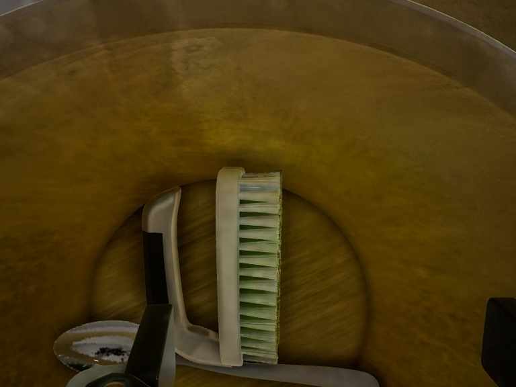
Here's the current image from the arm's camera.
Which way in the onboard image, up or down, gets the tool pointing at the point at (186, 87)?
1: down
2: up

2

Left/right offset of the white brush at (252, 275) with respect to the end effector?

Left: 0.015 m

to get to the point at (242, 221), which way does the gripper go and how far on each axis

Left: 0.020 m; up: 0.002 m; forward: 0.094 m

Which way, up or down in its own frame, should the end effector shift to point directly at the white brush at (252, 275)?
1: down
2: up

1

